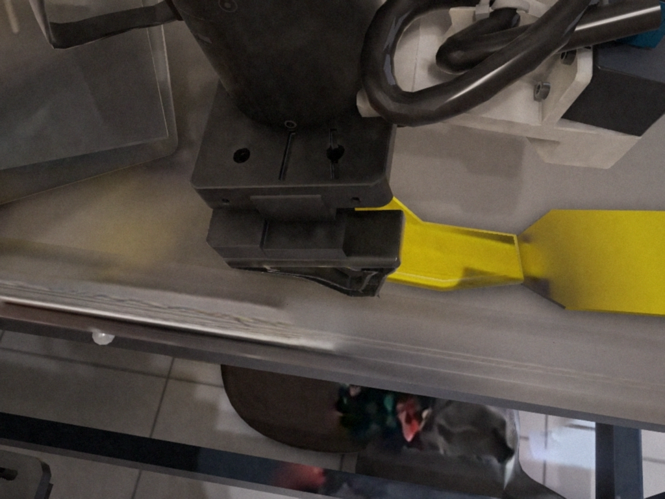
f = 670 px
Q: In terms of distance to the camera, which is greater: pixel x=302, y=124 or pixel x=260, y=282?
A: pixel x=260, y=282
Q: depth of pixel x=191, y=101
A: roughly 383 millimetres
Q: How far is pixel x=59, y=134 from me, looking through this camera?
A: roughly 302 millimetres
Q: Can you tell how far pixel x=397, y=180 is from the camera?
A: roughly 354 millimetres
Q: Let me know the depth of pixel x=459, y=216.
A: roughly 343 millimetres
